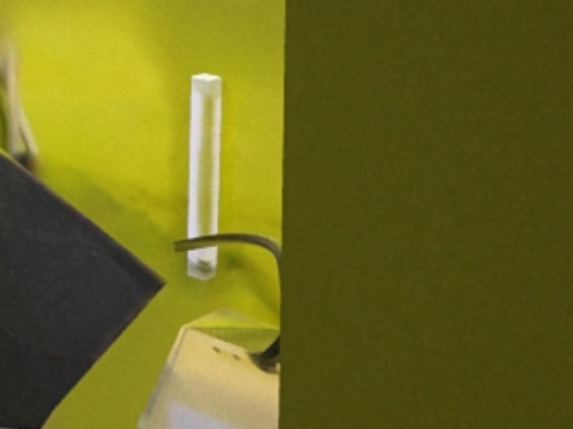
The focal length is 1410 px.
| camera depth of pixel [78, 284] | 79.8cm |
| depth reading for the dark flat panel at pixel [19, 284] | 82.4cm |
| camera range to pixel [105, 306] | 78.6cm |
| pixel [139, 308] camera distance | 77.3cm |
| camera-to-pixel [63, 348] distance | 80.2cm |
